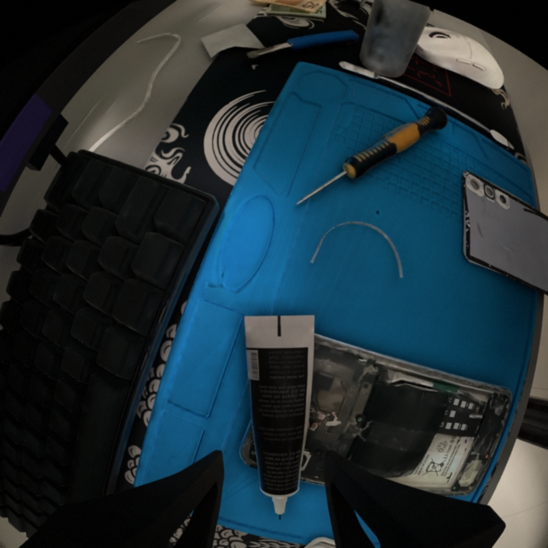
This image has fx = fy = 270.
Camera distance of the white computer mouse located at (x=480, y=71) in millimeters? Return JSON. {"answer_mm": 160}
How much distance separates the camera from the grey phone back cover located at (x=513, y=230) in millimeters? Return JSON. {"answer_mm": 143}
Distance of the paper sheet located at (x=229, y=37) from the lens in millimeters? Return JSON. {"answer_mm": 179}
Guess how far the point at (x=22, y=398) is from the lens. [millimeters] Return JSON. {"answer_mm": 96}
Of the black glue tube located at (x=276, y=403) and the point at (x=252, y=190), is the latter farther from the camera? Return JSON. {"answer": true}
